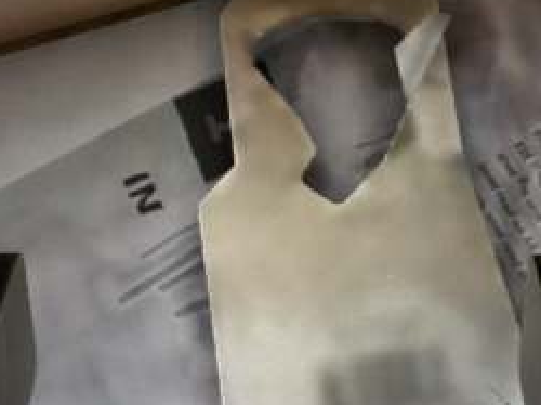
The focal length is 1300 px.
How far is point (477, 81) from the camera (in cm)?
27.2
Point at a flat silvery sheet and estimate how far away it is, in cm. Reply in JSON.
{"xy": [321, 367], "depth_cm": 24.1}
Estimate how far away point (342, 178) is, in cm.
26.3
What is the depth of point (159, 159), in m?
0.263
